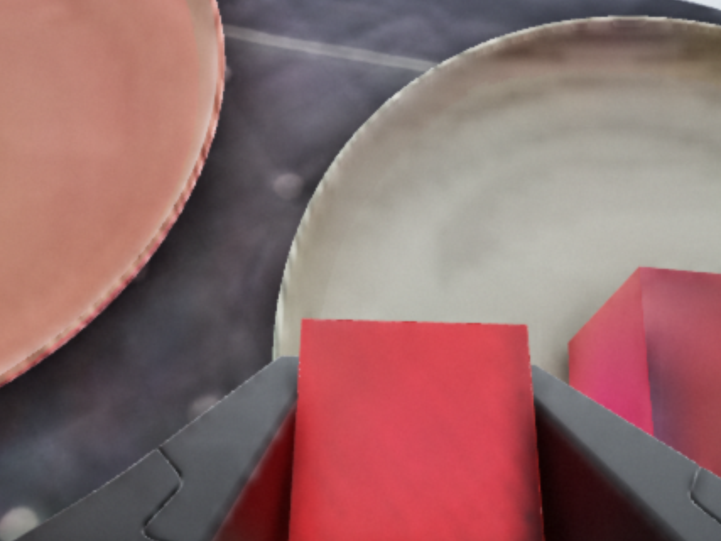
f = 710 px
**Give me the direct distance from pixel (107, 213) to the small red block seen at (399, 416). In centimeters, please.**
13.6 cm

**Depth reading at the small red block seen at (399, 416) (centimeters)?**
9.0 cm

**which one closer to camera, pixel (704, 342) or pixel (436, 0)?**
pixel (704, 342)

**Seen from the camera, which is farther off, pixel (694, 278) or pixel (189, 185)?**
pixel (189, 185)

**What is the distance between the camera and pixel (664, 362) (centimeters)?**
13.4 cm

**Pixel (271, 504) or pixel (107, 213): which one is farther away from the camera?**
pixel (107, 213)

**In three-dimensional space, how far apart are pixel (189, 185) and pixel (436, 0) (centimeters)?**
11.3 cm

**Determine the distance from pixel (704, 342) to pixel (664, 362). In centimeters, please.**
0.9 cm

